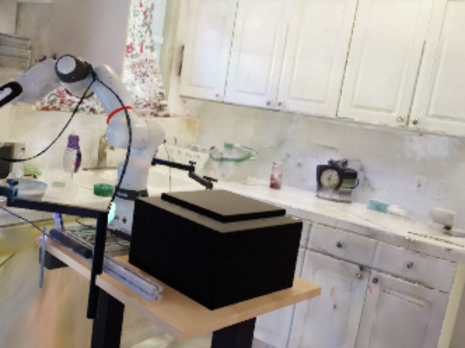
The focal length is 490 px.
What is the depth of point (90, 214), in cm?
139.6
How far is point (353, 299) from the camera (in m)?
2.46
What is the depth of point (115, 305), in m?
1.85
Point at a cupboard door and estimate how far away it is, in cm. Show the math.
Pixel: (318, 87)
Edges: (287, 44), (347, 53)
Size in the image = sqrt((347 - 287)**2 + (53 - 44)**2) = 61 px
Actual size ~ 36.9 cm
Depth = focal length * actual size / size in the image = 490 * 36.9 / 61 = 296.4 cm
